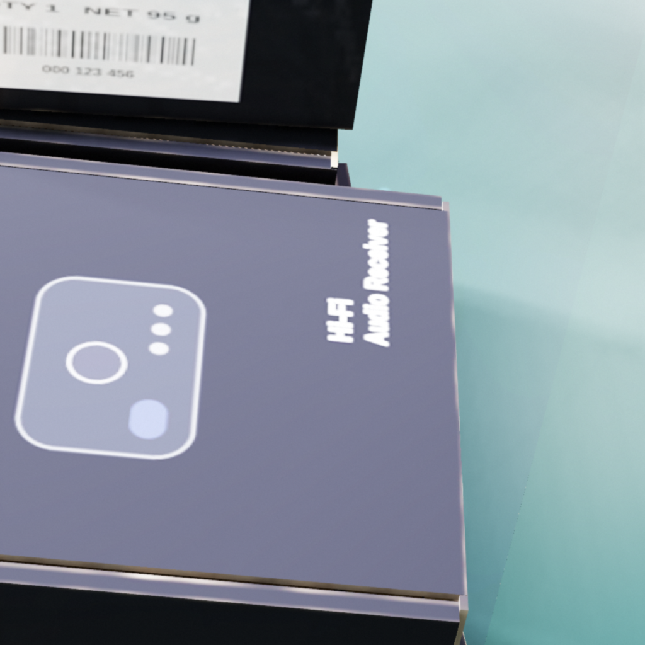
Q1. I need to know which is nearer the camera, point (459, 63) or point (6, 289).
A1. Point (6, 289).

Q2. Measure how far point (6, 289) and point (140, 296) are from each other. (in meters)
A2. Roughly 0.024 m.

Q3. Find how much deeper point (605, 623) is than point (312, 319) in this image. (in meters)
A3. Roughly 0.096 m.

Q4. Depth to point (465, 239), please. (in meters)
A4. Roughly 0.562 m.

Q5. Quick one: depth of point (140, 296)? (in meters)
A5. Roughly 0.371 m.

